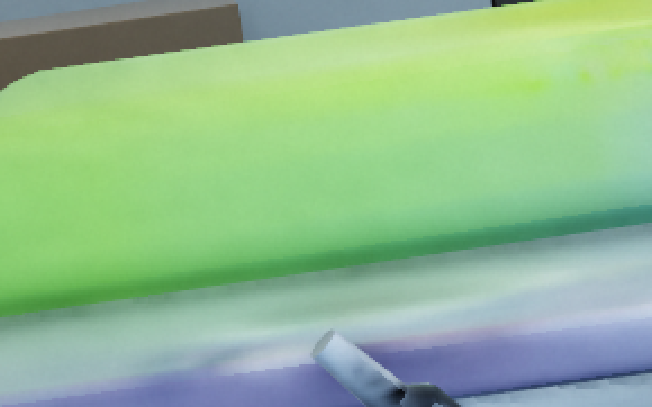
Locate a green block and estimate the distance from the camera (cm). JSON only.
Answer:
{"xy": [621, 88], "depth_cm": 28.7}

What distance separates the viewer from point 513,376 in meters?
0.246

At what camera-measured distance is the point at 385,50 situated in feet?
1.065

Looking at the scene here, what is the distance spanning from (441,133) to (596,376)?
6.3 centimetres

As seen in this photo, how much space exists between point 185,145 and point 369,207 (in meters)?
0.038

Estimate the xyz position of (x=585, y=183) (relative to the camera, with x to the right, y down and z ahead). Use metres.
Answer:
(0.052, -0.004, 0.290)

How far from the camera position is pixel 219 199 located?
288 millimetres

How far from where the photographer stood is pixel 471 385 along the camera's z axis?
0.808 feet

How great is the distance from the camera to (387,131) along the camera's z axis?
0.287m

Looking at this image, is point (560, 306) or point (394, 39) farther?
point (394, 39)

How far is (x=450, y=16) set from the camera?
1.259 feet

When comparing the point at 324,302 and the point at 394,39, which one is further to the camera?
the point at 394,39

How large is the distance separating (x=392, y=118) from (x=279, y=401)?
0.067 meters

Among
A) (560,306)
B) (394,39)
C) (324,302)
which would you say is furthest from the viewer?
(394,39)

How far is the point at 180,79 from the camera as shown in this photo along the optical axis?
32.4 cm

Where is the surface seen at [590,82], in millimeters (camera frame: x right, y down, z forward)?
(52, -24, 287)

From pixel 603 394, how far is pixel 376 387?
0.250 feet

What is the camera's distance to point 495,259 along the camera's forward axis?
11.35 inches
